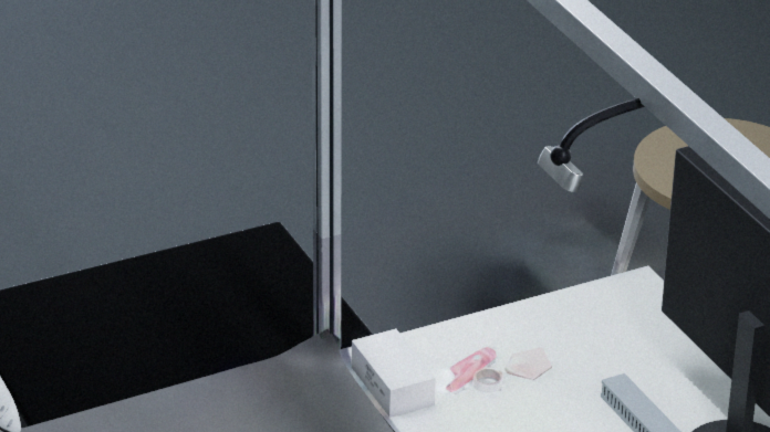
the white box physical width:
0.11 m
